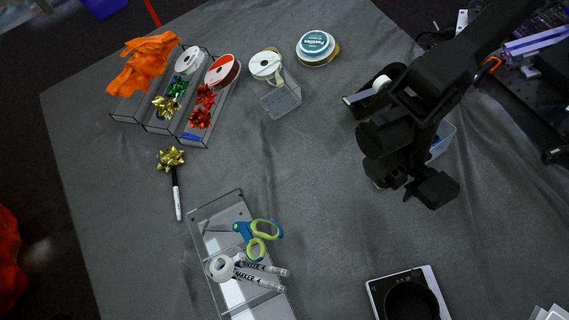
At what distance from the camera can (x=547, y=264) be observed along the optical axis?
790mm

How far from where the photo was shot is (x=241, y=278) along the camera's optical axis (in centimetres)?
84.8

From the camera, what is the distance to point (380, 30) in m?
1.138

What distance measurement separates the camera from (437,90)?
58.4 centimetres

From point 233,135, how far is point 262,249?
1.093 ft

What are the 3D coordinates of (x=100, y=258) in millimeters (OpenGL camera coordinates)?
(-402, -216, -983)

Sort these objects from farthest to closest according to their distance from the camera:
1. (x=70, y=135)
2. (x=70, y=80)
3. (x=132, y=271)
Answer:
(x=70, y=80), (x=70, y=135), (x=132, y=271)

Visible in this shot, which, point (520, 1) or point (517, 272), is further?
point (517, 272)

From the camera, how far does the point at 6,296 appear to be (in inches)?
60.33

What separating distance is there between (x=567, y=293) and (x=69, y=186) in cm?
107.5

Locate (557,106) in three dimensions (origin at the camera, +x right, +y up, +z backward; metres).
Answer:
(0.557, 0.110, -0.919)

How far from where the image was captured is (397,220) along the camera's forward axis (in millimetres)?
886

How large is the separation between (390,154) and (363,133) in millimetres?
86

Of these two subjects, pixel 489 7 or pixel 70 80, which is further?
pixel 70 80

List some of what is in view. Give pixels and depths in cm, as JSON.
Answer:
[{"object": "empty square clear container", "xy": [270, 83], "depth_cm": 108.8}, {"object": "marker", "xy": [254, 278], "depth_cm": 83.3}, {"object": "green bow", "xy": [175, 88], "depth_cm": 109.6}, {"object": "ribbon spool", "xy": [226, 65], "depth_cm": 110.2}, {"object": "clear tape dispenser", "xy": [218, 272], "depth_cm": 84.3}, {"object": "orange cloth", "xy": [151, 64], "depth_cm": 106.4}]

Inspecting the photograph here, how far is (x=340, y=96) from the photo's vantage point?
41.81 inches

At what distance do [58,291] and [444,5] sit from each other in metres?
2.077

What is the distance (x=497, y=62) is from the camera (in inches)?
38.91
